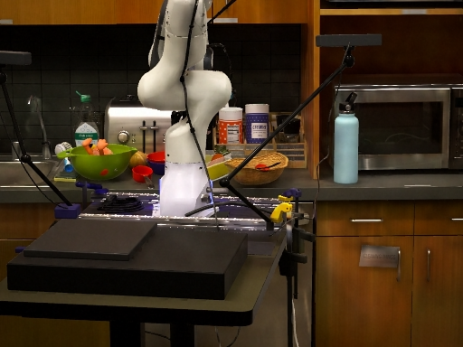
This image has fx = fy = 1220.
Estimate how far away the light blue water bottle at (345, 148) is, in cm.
369.3
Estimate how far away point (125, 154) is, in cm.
375.4
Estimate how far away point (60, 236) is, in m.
2.813
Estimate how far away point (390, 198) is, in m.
3.679
